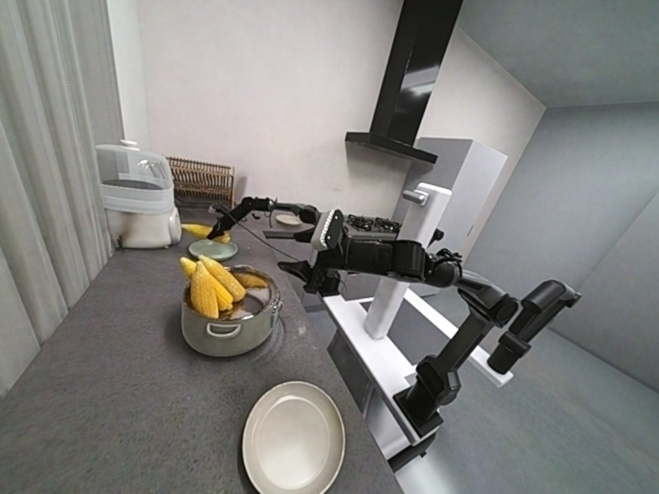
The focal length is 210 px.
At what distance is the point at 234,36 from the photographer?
1.362 m

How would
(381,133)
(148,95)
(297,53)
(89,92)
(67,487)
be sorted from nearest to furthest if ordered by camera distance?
(67,487) < (89,92) < (148,95) < (297,53) < (381,133)

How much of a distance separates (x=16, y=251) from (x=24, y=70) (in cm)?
37.1

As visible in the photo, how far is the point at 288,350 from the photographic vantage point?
0.617m

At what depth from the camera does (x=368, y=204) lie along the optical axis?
2452 millimetres

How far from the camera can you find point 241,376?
51.9cm

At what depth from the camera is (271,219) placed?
1.658 m

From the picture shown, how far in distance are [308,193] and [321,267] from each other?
1.776 metres

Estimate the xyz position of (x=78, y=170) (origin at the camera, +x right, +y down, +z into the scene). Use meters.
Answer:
(-0.731, -0.222, 0.615)

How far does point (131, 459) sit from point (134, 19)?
1.798 metres

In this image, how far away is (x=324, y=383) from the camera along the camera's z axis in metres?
0.551

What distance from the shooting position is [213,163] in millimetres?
1550

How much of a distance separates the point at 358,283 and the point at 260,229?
1.113 meters

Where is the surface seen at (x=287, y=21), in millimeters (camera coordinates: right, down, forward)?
(-284, -1542, 1445)

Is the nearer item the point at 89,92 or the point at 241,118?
the point at 89,92

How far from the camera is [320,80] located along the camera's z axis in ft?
5.527

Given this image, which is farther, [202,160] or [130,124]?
[202,160]

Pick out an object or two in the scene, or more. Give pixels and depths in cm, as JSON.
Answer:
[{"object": "kitchen appliance", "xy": [146, 190], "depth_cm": 80.4}, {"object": "dish rack", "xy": [192, 197], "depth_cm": 150.7}, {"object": "yellow corn", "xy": [206, 291], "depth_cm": 53.3}, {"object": "cooking pot", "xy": [257, 322], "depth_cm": 54.1}, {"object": "white plate", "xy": [283, 424], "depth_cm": 44.5}]
